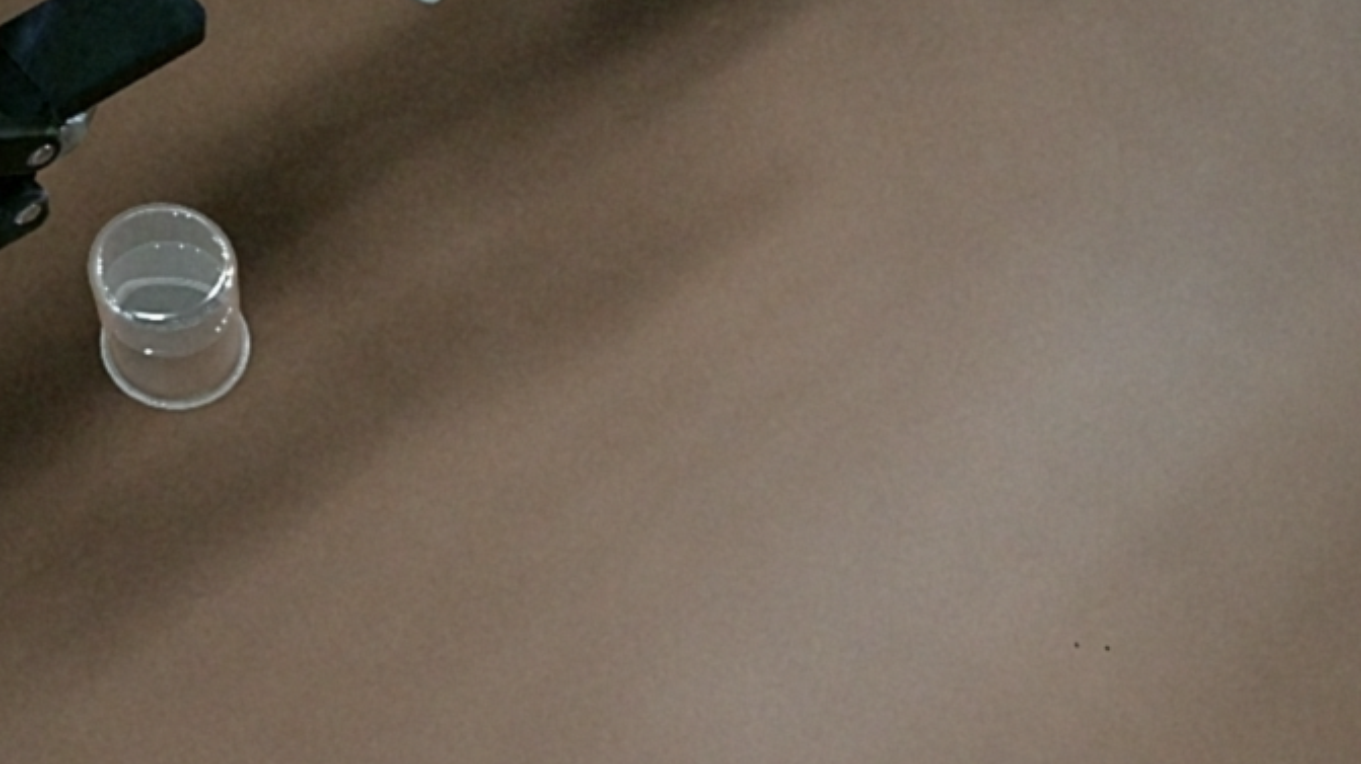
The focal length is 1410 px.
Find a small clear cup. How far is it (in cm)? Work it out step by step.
Pixel: (149, 274)
Opposite edges: (99, 317), (239, 294)
Apparent span = √((239 − 99)² + (317 − 294)²) = 142 px
Real span ≈ 4.3 cm
Distance = focal length × real span ÷ apparent span = 1410 × 4.3 ÷ 142 = 42.7 cm
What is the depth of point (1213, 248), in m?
0.60
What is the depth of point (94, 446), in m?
0.47
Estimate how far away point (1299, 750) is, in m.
0.54
